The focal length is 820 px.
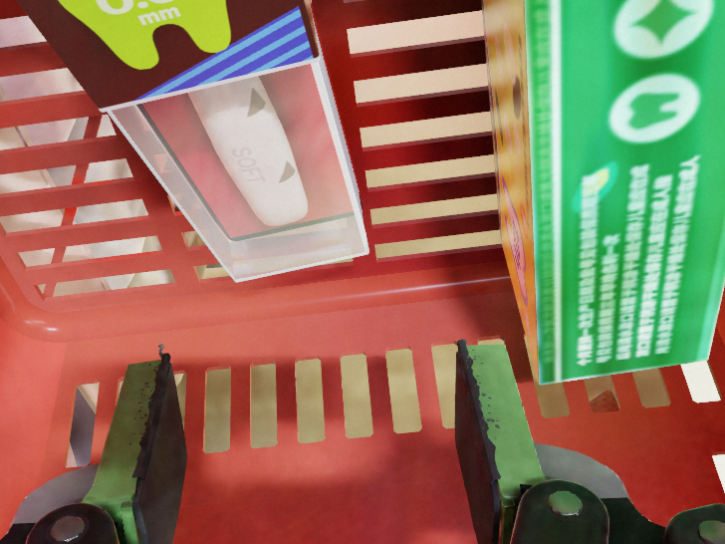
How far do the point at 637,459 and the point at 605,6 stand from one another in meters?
0.14

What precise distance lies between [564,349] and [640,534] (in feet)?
0.30

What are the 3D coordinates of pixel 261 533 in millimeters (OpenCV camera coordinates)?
(-28, 71, 225)

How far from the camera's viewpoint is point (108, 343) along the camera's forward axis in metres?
0.26

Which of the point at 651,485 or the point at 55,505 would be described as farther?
the point at 651,485

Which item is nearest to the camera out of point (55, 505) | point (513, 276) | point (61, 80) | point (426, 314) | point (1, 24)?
point (55, 505)

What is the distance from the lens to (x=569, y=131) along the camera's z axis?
0.15 metres

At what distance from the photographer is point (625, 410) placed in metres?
0.24

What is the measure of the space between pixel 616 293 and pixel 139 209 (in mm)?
319

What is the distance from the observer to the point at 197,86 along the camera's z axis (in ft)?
0.45

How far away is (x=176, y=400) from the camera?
0.506 feet

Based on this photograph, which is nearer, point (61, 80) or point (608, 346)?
point (608, 346)

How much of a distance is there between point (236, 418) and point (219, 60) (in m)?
0.14

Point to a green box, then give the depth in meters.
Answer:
(629,135), 0.155 meters

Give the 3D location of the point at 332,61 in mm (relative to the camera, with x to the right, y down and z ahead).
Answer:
(-8, -52, 202)

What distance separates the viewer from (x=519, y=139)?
0.550 feet

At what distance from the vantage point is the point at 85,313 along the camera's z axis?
266 mm

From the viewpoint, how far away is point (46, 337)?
0.27 meters
